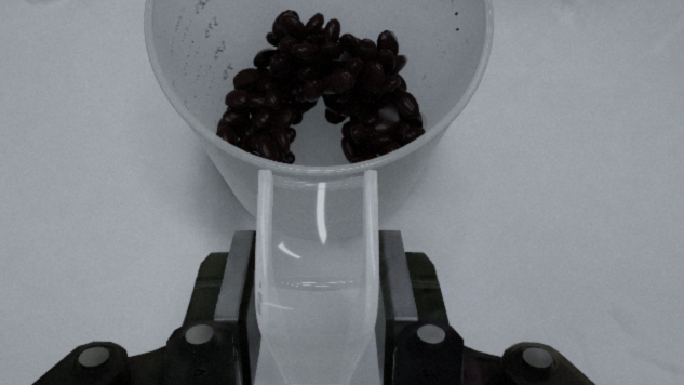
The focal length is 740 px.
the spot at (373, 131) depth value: 24 centimetres
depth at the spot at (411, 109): 24 centimetres
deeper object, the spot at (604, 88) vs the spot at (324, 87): the spot at (604, 88)
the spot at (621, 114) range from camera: 27 centimetres
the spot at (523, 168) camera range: 26 centimetres
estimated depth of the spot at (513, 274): 25 centimetres
